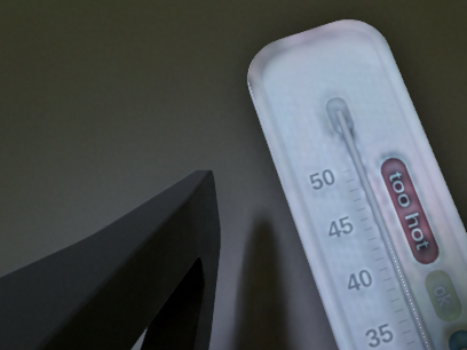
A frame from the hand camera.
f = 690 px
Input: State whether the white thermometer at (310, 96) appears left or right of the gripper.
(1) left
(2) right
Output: 1
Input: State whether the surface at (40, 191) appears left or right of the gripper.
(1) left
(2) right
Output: 1
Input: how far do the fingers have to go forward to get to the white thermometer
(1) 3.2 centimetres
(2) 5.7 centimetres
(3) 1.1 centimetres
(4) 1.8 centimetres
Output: 1
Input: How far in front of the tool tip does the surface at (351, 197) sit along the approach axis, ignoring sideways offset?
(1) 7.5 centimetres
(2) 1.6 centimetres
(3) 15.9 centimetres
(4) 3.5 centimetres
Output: 2
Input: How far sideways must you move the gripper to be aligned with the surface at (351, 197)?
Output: left by 0.6 centimetres
